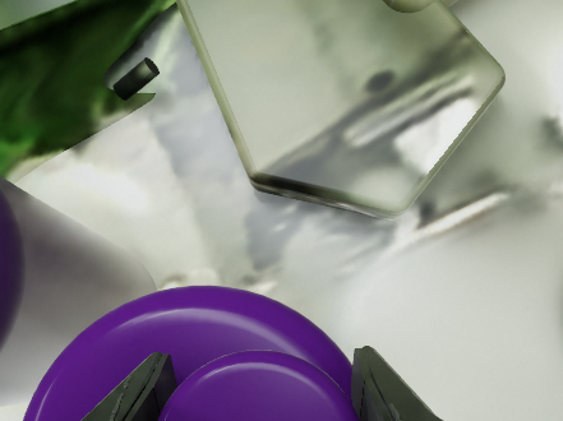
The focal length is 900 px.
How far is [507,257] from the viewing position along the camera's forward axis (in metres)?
0.524

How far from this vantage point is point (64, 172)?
54.1cm

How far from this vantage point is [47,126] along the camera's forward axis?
53.6 centimetres

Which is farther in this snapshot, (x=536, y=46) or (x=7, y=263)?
(x=536, y=46)

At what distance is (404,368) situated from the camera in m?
0.516

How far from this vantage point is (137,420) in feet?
0.385

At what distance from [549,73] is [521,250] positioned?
110mm

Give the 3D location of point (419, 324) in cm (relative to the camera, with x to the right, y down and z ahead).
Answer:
(8.0, 6.6, 51.9)

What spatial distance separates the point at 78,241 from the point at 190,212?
0.178 m

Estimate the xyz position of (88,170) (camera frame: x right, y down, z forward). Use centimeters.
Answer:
(-11.4, -2.4, 54.1)

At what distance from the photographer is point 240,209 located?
1.752 ft

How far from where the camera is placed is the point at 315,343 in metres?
0.158

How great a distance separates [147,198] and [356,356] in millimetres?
407

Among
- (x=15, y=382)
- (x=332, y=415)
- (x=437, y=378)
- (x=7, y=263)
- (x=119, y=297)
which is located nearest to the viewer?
(x=332, y=415)

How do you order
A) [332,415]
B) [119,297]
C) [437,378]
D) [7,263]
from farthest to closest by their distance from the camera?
1. [437,378]
2. [119,297]
3. [7,263]
4. [332,415]

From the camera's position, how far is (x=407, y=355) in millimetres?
517

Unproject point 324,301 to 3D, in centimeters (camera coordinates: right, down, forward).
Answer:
(2.5, 5.3, 52.4)

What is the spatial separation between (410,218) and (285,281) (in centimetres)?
8.2

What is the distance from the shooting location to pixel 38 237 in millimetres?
297

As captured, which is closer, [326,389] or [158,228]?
[326,389]

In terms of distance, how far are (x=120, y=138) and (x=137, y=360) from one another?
1.308ft

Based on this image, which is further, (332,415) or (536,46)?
(536,46)

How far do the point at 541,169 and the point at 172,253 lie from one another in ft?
0.733
